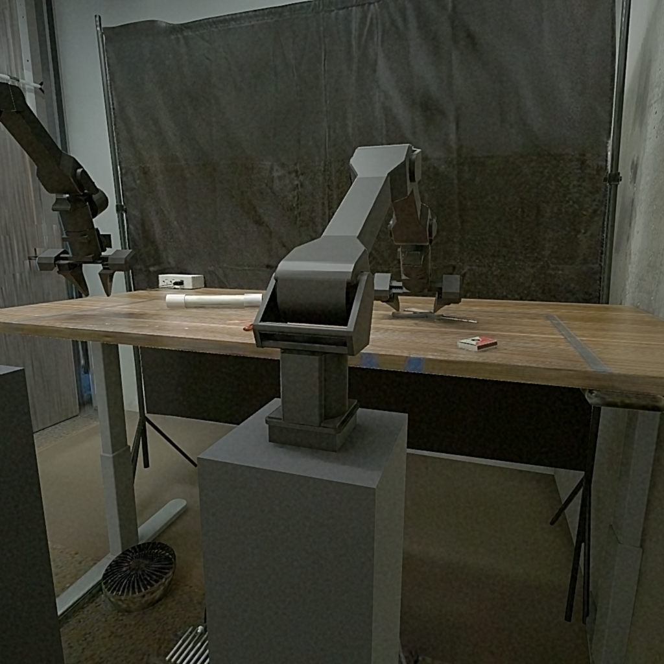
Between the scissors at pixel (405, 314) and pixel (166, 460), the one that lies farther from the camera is pixel (166, 460).
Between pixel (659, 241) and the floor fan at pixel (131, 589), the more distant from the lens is the floor fan at pixel (131, 589).
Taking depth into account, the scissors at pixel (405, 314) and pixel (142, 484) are 1.55 metres apart.
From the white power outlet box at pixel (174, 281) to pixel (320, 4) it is 0.97 metres.
